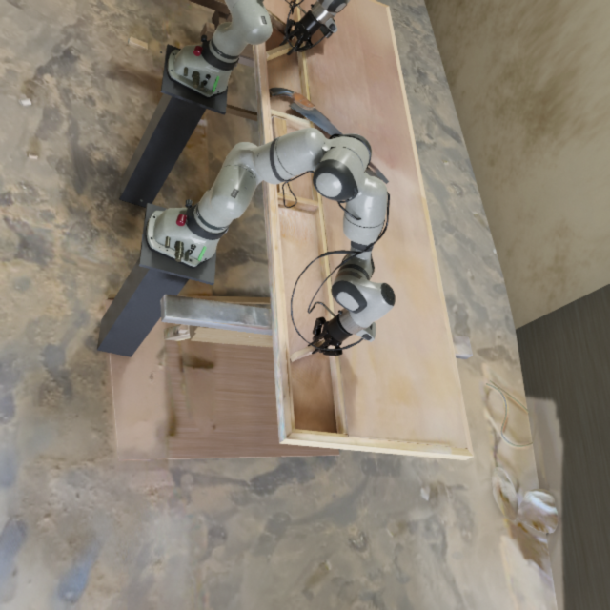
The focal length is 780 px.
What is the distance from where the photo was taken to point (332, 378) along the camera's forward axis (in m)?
2.478

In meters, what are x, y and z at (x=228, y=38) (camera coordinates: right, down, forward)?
(-0.252, -0.875, 2.566)

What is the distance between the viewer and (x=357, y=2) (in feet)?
11.310

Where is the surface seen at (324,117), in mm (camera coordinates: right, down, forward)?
(74, -708, 2953)

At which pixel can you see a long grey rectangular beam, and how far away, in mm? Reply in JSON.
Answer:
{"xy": [227, 326], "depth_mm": 2417}

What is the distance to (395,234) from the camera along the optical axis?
112.86 inches

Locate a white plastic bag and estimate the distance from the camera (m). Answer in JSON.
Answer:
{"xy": [544, 514], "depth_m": 3.489}

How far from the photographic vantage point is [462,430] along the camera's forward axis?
2.593 meters

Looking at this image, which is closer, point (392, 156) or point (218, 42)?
point (218, 42)

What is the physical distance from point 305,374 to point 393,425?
322mm

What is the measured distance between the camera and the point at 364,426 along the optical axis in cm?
240.8

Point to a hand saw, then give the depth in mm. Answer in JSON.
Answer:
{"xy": [306, 109], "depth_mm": 2944}

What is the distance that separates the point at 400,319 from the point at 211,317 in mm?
687

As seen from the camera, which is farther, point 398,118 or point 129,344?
point 398,118

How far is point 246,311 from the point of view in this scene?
8.058ft

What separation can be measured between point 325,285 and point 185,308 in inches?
20.00

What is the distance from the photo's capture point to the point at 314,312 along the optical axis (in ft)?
8.435

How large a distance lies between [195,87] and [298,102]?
446 mm

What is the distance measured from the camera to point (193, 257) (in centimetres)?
238.5
